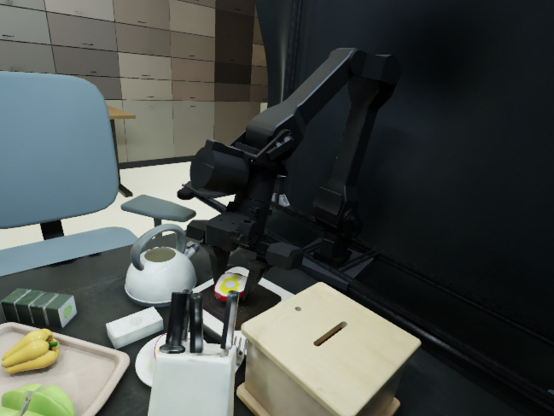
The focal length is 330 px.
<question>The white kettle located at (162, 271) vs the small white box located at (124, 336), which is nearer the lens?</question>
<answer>small white box</answer>
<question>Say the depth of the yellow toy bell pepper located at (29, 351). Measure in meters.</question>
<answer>0.391</answer>
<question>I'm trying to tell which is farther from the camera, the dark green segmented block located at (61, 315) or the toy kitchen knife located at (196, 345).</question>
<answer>dark green segmented block</answer>
